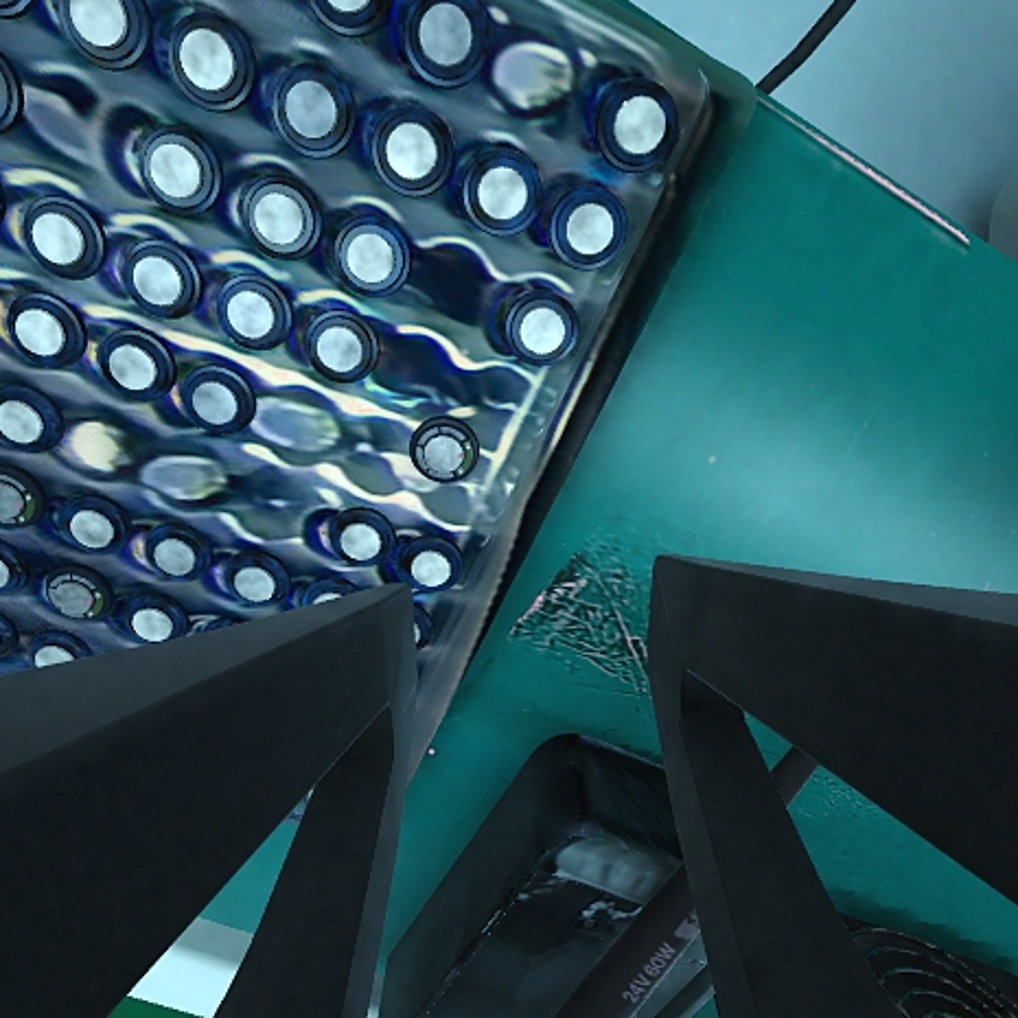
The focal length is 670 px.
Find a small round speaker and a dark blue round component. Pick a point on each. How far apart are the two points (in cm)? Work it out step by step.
Small round speaker: at (436, 445), depth ~ 14.9 cm
Dark blue round component: at (18, 410), depth ~ 14.5 cm
Offset in the image plane ~ 9.1 cm
Depth offset = 14.9 - 14.5 = 0.4 cm
Distance = sqrt(offset in the image plane**2 + depth offset**2) = sqrt(9.1**2 + 0.4**2) = 9.1 cm
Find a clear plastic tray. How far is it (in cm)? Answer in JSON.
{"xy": [220, 482], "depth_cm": 15.6}
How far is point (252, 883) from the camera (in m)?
0.228
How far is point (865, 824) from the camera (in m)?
0.221
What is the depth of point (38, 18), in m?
0.120
